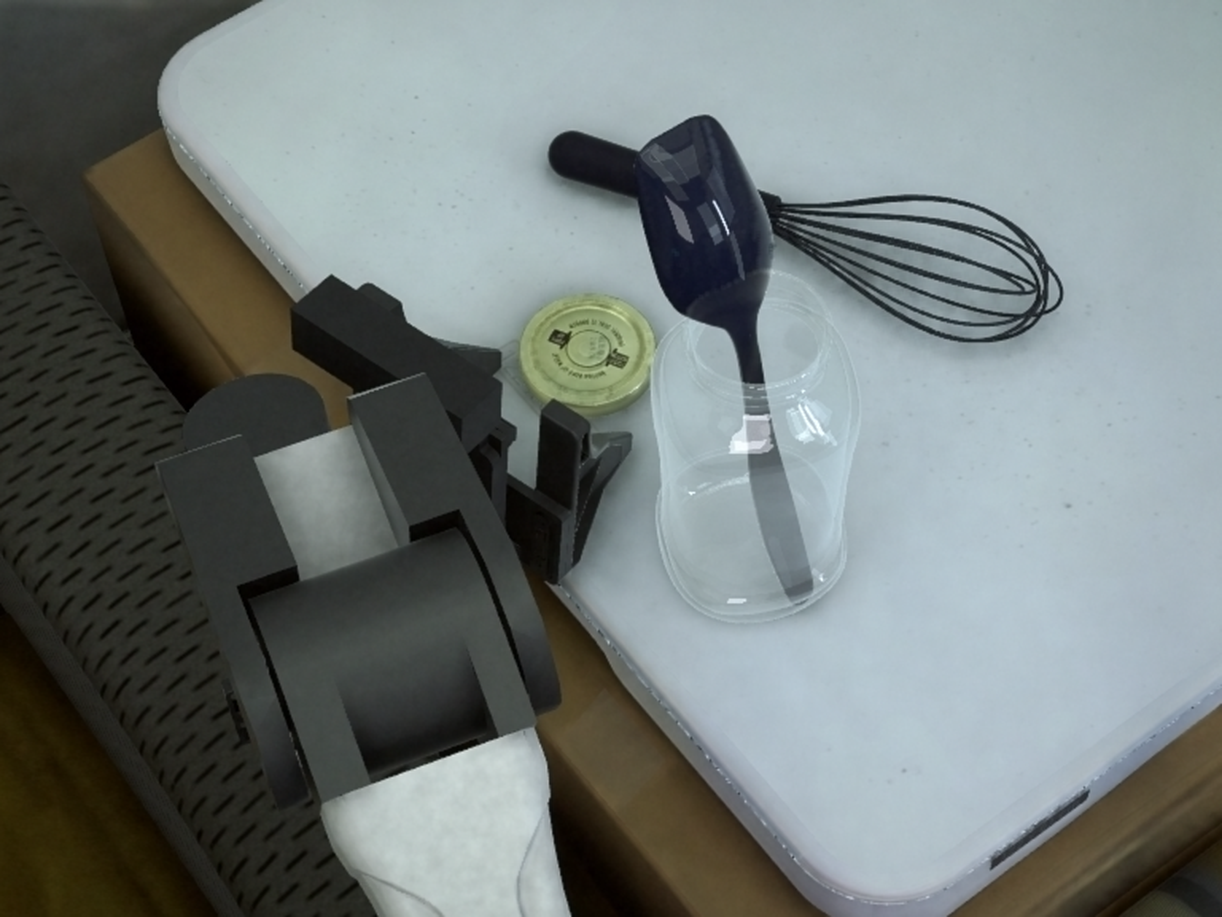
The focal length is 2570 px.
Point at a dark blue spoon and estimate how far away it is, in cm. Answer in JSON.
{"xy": [707, 220], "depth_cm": 99.3}
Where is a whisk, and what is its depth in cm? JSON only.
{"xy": [772, 202], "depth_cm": 123.1}
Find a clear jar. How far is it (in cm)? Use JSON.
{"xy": [758, 565], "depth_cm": 109.9}
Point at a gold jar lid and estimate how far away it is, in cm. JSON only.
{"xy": [608, 376], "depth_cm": 120.5}
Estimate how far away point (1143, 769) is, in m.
1.133
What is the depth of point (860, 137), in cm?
129.3
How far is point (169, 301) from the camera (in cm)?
133.2
